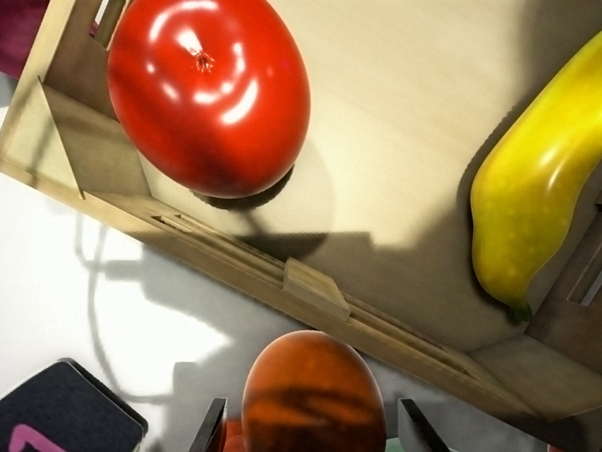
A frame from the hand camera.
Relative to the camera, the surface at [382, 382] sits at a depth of 15.8 cm.
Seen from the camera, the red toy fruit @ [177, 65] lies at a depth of 6.4 cm.
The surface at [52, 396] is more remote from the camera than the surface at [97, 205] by 3.4 cm.
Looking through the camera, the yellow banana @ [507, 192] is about 11.7 cm away.
